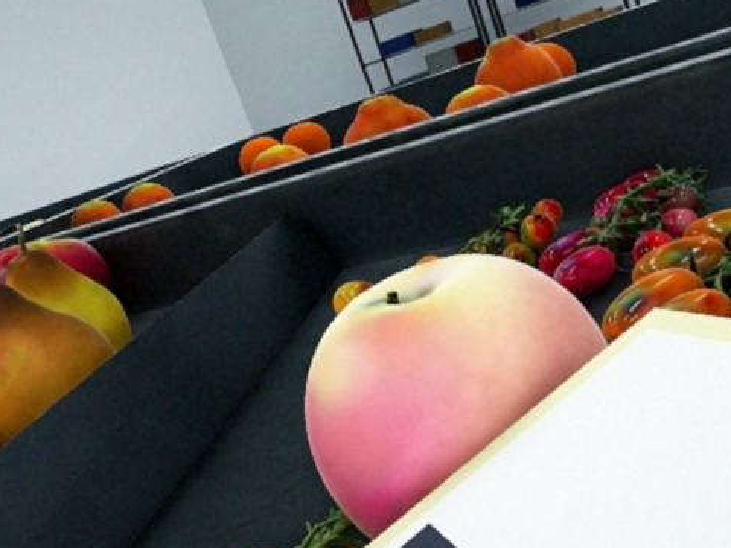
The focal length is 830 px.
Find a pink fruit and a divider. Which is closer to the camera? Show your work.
Pink fruit: at (402, 372), depth ~ 18.6 cm
Divider: at (81, 460), depth ~ 30.0 cm
Comparison: 18.6 < 30.0
Answer: pink fruit
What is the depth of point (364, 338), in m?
0.20
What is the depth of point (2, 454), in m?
0.28
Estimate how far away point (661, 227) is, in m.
0.39
